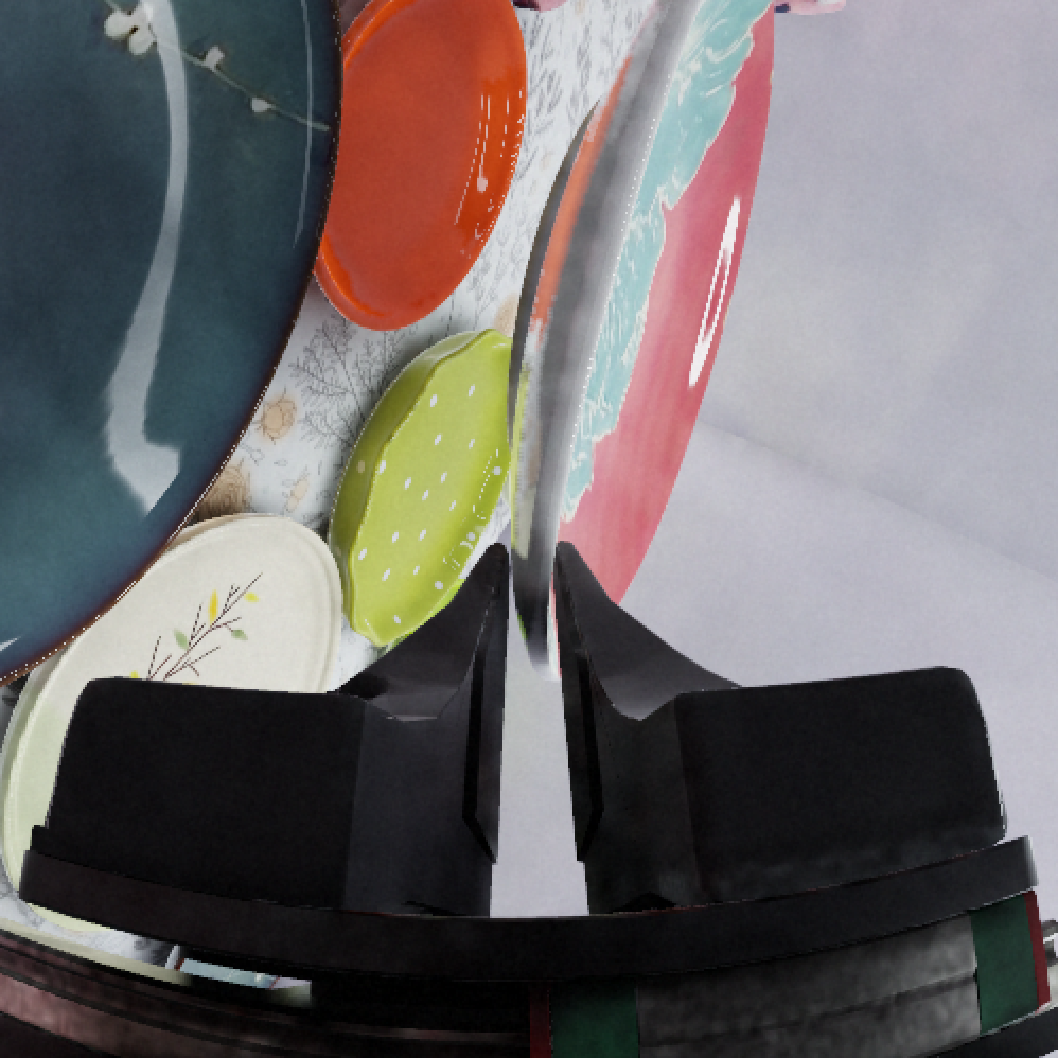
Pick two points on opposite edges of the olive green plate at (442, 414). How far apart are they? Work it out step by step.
Physical size ≈ 17.7 cm
Opposite edges: (349, 626), (498, 330)
Apparent size = √((498 - 349)² + (626 - 330)²) = 331 px
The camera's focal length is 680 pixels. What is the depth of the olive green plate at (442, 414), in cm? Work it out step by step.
Distance from the camera = focal length · physical size / apparent size = 680 · 17.7 / 331 = 36.4 cm
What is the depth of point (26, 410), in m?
0.13
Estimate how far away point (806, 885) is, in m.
0.03
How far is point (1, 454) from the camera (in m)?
0.13
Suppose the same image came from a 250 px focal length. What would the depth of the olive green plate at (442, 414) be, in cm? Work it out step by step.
Distance from the camera = focal length · physical size / apparent size = 250 · 17.7 / 331 = 13.4 cm
